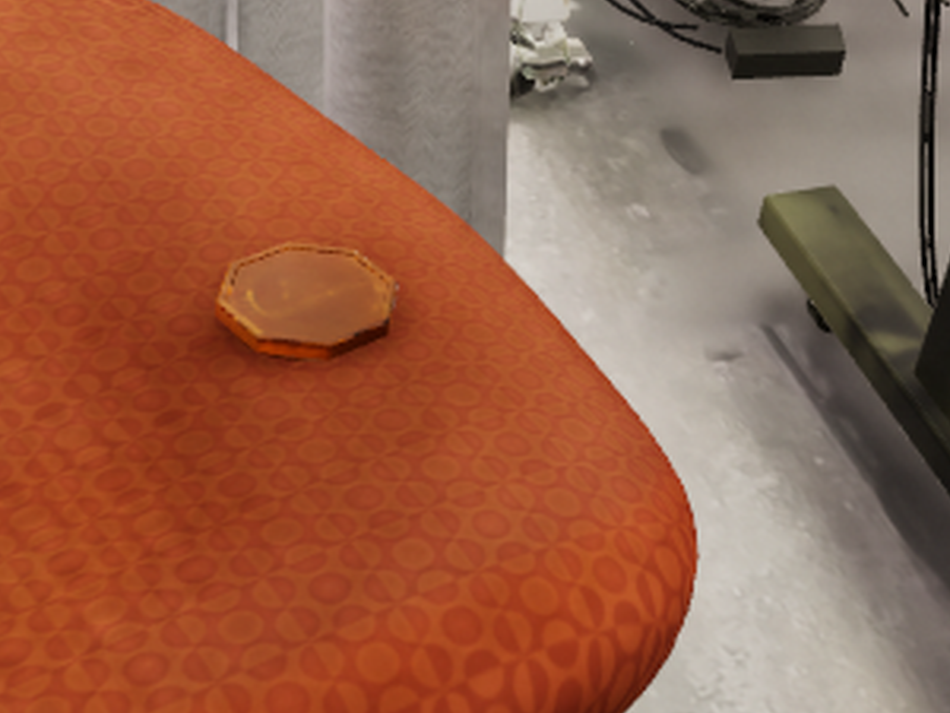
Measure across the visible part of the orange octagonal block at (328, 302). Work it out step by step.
Real size ≈ 6.4 cm
Opposite edges: (221, 291), (392, 310)
Size in the image = √((392 − 221)² + (310 − 291)²) = 172 px
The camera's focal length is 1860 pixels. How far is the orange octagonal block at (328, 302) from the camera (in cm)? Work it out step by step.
Depth = focal length × real size / size in the image = 1860 × 6.4 / 172 = 69.2 cm
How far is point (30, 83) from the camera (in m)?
0.779
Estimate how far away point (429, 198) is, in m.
0.788
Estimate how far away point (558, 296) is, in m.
1.590
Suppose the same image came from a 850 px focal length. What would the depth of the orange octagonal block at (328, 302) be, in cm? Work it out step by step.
Depth = focal length × real size / size in the image = 850 × 6.4 / 172 = 31.6 cm
